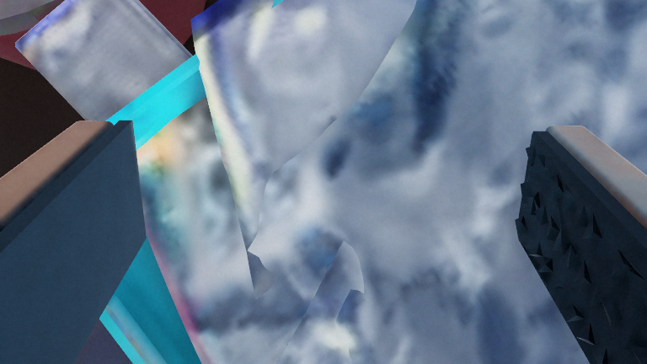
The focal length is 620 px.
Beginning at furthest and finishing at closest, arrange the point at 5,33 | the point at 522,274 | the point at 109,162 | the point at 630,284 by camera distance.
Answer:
the point at 5,33 > the point at 522,274 > the point at 109,162 > the point at 630,284

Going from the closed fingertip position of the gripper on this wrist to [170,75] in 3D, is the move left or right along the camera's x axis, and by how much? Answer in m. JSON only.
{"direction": "left", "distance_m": 0.034}

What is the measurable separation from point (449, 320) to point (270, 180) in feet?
0.166

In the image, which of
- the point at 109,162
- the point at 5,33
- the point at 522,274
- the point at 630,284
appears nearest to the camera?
the point at 630,284

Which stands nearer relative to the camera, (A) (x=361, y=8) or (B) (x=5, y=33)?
(A) (x=361, y=8)

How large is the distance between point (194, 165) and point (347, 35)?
4.7 cm

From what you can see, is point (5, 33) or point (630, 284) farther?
point (5, 33)

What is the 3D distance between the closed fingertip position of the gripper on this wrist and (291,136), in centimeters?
4.7

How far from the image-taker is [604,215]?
0.225 ft

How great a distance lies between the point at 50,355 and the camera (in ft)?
0.220

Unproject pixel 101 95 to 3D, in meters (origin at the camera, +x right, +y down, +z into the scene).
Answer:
(-0.067, -0.026, 0.187)

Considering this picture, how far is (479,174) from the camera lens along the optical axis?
0.430 ft

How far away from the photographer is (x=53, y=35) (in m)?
0.189

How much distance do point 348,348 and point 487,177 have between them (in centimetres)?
4.8

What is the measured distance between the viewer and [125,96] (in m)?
0.187

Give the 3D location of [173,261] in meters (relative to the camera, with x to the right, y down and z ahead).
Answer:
(-0.035, 0.019, 0.147)

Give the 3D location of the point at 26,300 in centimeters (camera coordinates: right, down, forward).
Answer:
(-2.9, 1.2, 6.2)

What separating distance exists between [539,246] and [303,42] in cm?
7.4

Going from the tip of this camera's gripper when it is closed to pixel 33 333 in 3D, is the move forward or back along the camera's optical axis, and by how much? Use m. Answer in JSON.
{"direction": "back", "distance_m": 0.035}

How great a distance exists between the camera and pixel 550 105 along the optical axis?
13.6 centimetres

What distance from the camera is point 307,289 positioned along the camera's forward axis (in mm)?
141

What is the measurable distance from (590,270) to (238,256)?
0.088 meters

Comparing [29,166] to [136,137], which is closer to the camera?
[29,166]

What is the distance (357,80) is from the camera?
0.141m

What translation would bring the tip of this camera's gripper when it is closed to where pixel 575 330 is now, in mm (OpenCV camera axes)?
(30, 18, -21)

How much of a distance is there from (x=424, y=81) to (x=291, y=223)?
4.4cm

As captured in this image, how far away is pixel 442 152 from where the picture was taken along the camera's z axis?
0.133 meters
